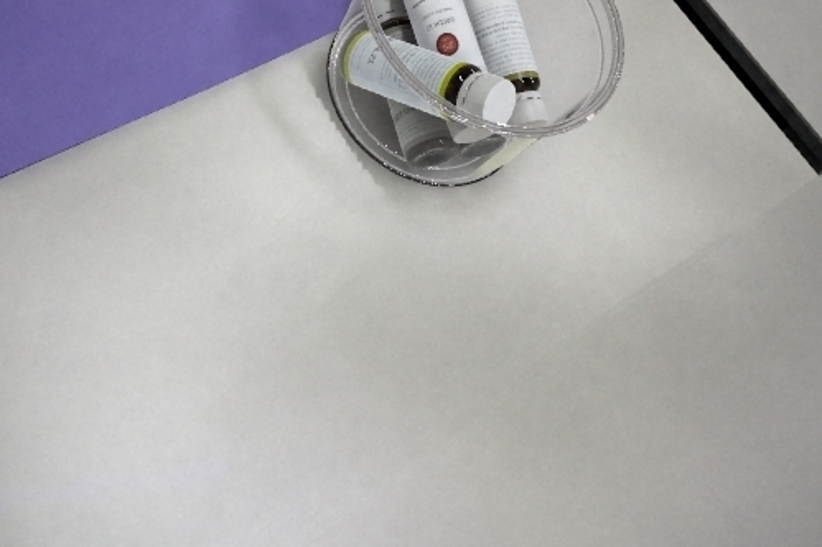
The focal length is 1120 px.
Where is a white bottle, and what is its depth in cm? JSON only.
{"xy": [499, 4], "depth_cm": 47.5}
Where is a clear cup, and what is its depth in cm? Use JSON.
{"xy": [369, 81], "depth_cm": 44.9}
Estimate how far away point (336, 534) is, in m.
0.413
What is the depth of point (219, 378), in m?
0.423
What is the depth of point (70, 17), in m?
0.464
